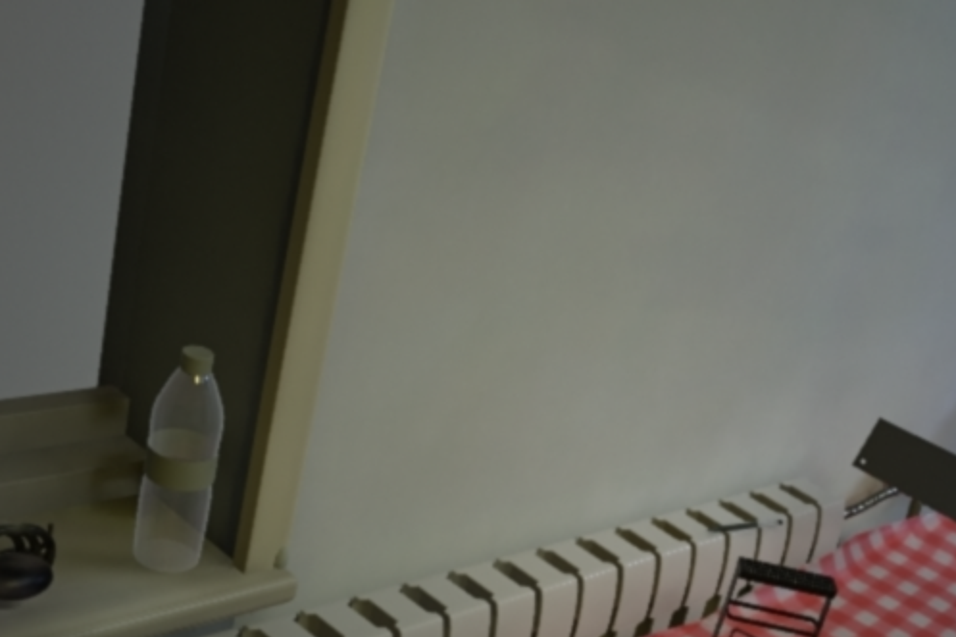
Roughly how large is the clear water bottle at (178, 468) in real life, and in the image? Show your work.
Physical size ≈ 22.2 cm
Edges: (162, 571), (199, 346)
Size in the image = √((199 − 162)² + (571 − 346)²) = 228 px
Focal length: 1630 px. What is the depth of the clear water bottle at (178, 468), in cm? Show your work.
Depth = focal length × physical size ÷ size in the image = 1630 × 22.2 ÷ 228 = 158.7 cm
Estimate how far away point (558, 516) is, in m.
1.951
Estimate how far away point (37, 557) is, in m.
1.440
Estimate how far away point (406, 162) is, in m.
1.489
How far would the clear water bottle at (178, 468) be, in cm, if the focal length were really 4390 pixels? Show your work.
Depth = focal length × physical size ÷ size in the image = 4390 × 22.2 ÷ 228 = 427.4 cm
